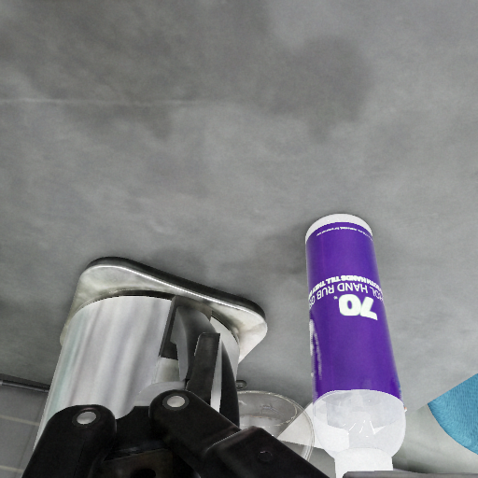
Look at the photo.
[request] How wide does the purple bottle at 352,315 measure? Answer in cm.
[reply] 5
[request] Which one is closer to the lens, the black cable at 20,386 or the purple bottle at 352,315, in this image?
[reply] purple bottle
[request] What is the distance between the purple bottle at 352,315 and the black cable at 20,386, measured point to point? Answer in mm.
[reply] 419
